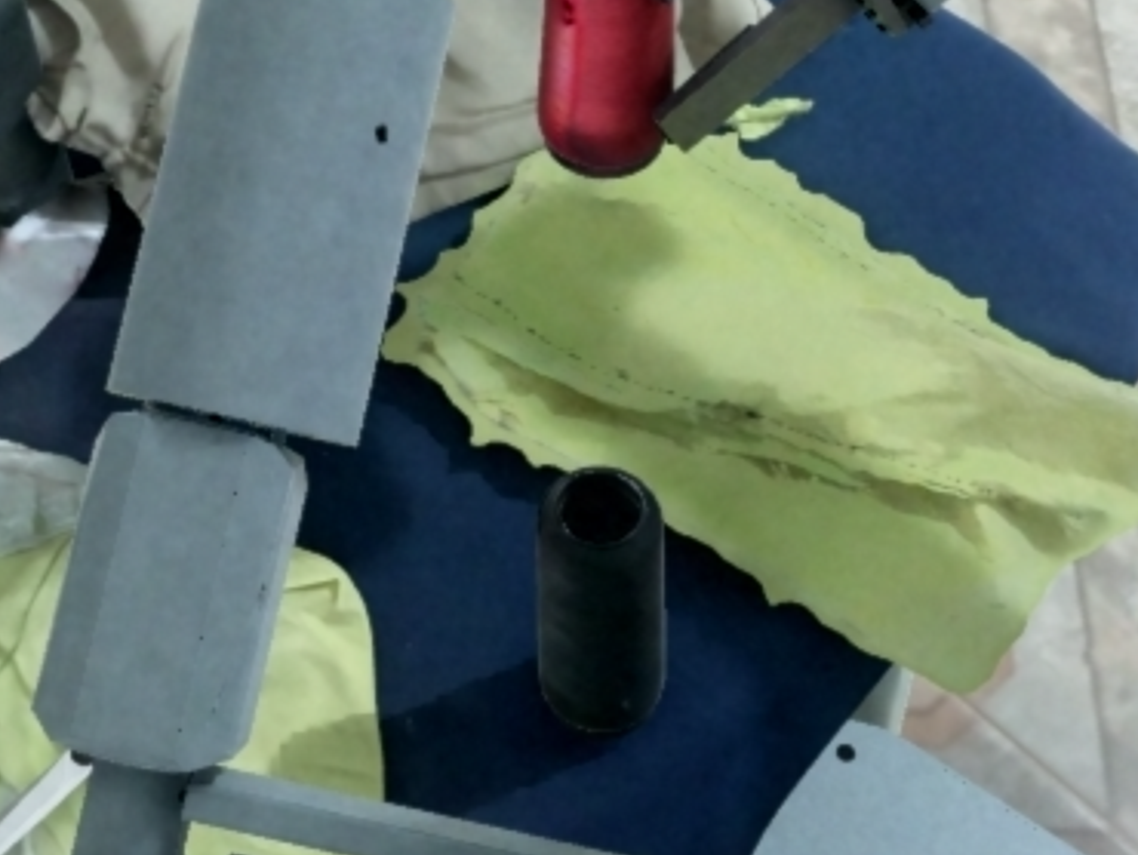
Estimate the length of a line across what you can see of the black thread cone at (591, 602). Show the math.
Real size ≈ 4.8 cm
Opposite edges: (538, 602), (663, 602)
Size in the image = 663 − 538 = 125 px
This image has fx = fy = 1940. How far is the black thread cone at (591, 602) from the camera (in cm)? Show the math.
Depth = focal length × real size ÷ size in the image = 1940 × 4.8 ÷ 125 = 74.5 cm
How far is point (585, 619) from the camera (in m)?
0.732
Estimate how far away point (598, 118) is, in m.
0.770
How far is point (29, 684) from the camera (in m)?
0.798
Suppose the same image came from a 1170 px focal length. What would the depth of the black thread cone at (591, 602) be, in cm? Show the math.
Depth = focal length × real size ÷ size in the image = 1170 × 4.8 ÷ 125 = 44.9 cm
